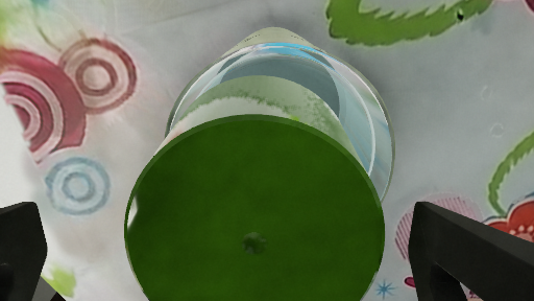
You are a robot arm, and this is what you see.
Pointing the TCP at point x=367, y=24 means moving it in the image up.
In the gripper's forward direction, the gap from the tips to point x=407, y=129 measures 100 mm.
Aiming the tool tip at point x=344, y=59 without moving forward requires 41 mm right and 9 mm up.
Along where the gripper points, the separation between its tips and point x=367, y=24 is 107 mm.
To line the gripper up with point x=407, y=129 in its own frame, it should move 69 mm right and 20 mm down.
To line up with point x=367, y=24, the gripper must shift right.
